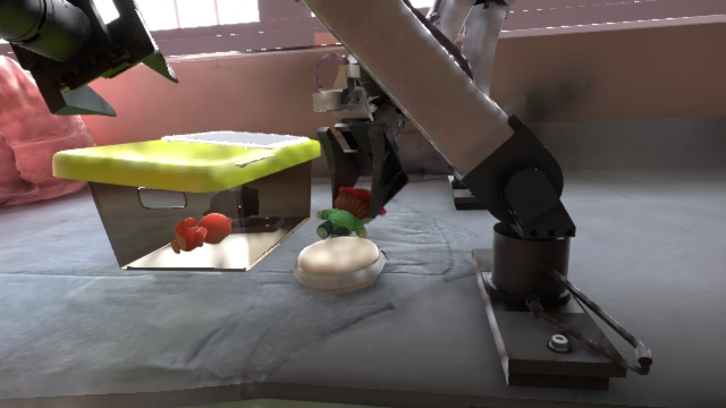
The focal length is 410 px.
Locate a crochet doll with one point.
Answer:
[353, 218]

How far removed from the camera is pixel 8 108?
86.1 centimetres

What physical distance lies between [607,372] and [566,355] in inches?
1.00

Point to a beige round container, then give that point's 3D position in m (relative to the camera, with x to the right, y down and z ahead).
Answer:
[342,269], at (-0.022, 0.067, 0.422)

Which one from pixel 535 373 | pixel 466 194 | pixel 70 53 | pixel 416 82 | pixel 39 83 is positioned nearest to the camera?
pixel 535 373

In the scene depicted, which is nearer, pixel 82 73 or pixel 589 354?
pixel 589 354

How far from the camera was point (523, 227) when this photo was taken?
0.312 meters

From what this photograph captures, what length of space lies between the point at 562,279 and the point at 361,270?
7.54 inches

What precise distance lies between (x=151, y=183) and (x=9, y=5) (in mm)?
176

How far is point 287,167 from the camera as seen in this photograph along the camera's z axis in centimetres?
58.1

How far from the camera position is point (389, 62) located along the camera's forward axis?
0.302 meters

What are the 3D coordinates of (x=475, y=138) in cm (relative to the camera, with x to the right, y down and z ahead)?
(8.4, -4.9, 30.4)

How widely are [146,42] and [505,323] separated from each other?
0.435 metres

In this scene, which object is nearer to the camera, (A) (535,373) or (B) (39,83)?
(A) (535,373)

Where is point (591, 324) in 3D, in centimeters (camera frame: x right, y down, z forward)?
(17.2, 9.1, 30.8)

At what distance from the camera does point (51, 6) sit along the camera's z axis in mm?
359

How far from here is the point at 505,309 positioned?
1.106 ft

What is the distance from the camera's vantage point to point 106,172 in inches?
16.70

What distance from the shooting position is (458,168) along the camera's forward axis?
0.315 metres

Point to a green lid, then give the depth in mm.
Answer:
[142, 164], 415 mm
